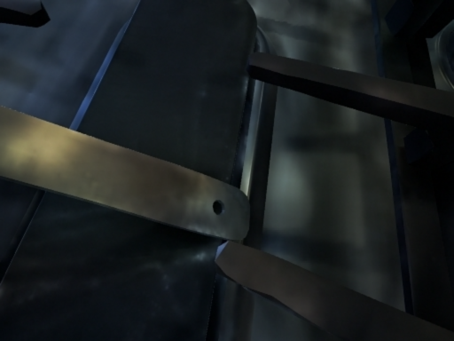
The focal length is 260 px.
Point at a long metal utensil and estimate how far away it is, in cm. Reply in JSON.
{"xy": [121, 172], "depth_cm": 7.0}
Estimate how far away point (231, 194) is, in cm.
10.3
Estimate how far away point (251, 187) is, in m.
0.128
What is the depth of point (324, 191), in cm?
14.2
